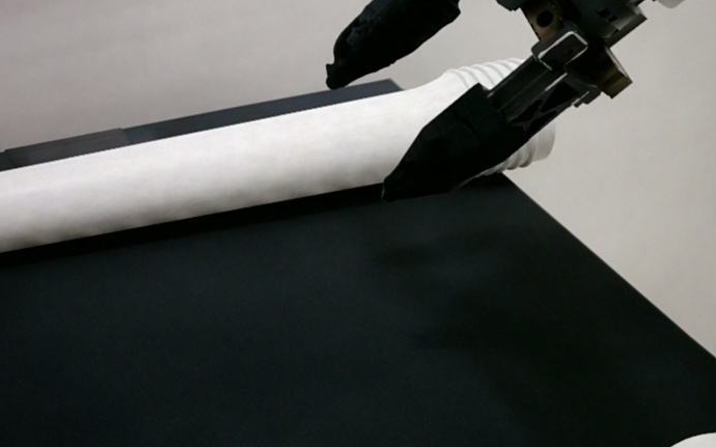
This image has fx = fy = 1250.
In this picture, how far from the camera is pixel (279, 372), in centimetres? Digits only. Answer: 47.3
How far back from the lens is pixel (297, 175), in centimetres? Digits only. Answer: 55.6
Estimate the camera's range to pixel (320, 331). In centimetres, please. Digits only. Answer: 49.6
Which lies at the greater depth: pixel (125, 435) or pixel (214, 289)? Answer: pixel (214, 289)
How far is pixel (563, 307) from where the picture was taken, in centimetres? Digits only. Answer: 51.0
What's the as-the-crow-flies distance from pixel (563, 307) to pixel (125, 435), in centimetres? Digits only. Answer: 18.4
